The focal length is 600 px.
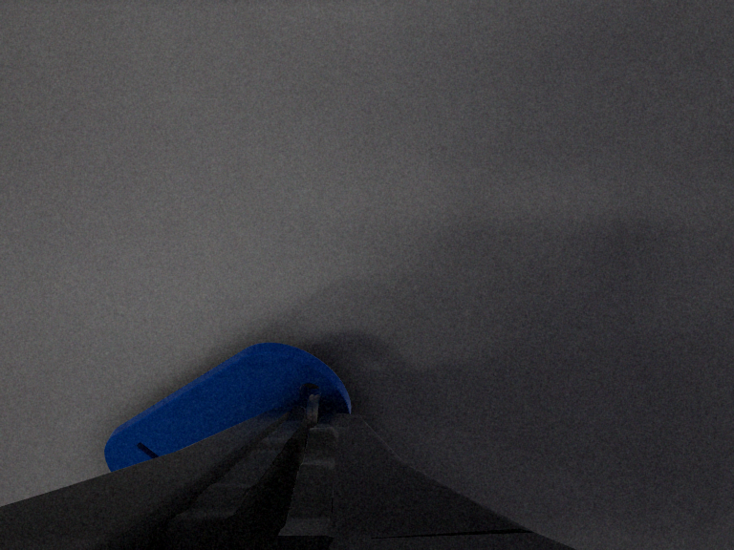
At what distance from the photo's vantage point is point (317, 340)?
0.379 ft

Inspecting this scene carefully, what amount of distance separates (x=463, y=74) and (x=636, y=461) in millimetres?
82

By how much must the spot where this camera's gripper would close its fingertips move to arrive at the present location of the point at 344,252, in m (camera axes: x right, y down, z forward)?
(0.004, -0.024, 0.023)

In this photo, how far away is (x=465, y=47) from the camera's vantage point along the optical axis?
115 mm

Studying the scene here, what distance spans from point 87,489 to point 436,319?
0.263 ft

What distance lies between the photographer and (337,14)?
11.6 centimetres

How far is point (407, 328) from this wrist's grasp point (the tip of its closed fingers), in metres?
0.03

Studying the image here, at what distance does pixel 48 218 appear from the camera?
11.6 centimetres

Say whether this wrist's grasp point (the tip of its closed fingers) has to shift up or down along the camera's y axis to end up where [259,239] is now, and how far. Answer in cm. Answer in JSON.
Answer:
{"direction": "up", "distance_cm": 2.7}

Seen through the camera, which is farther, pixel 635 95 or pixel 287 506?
pixel 635 95

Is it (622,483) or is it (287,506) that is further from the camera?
(622,483)

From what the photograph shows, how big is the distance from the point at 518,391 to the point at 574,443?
0.01m

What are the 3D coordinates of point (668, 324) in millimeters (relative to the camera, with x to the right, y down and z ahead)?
(58, 9, 115)

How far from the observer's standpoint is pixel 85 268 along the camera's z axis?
0.12 meters

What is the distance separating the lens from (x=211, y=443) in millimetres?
61

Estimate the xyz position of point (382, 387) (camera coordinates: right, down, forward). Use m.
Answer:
(0.003, 0.022, 0.115)

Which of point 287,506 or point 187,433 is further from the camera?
point 187,433

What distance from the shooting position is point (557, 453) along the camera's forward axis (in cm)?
11.5

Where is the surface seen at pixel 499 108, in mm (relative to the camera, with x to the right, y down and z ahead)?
(26, -32, 115)

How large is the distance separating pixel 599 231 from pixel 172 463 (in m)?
0.09

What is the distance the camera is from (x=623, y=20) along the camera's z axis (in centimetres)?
11.5

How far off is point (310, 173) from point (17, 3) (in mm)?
66

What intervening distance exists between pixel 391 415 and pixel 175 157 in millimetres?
65

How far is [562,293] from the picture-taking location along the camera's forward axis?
0.12 m

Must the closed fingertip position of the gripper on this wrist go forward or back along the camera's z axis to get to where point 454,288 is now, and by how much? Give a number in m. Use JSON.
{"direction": "forward", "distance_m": 0.022}
